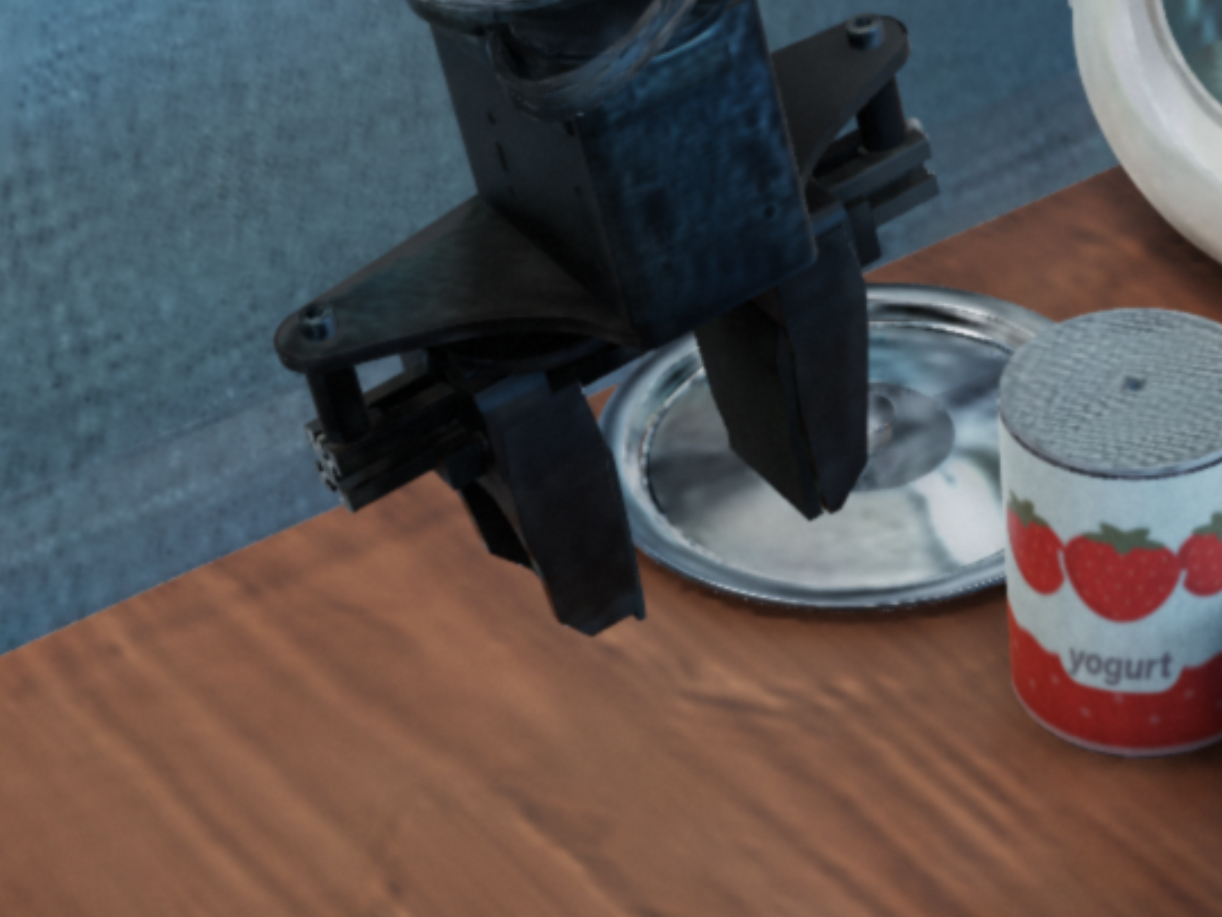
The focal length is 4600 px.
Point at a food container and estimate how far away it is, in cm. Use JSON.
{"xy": [1089, 467], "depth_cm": 73.2}
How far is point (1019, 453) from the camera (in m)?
0.743
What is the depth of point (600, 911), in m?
0.745
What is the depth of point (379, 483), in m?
0.638
